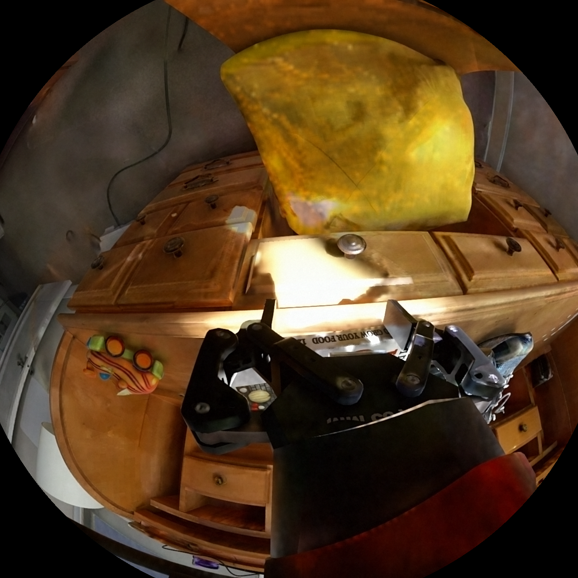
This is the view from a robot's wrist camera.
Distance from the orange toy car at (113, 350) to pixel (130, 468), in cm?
37.8 centimetres

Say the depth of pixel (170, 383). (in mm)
374 millimetres

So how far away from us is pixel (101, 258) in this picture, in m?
0.278 metres

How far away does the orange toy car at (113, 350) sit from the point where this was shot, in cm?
20.5 centimetres

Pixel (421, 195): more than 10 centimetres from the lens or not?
Yep

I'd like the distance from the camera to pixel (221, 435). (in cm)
6.4 centimetres

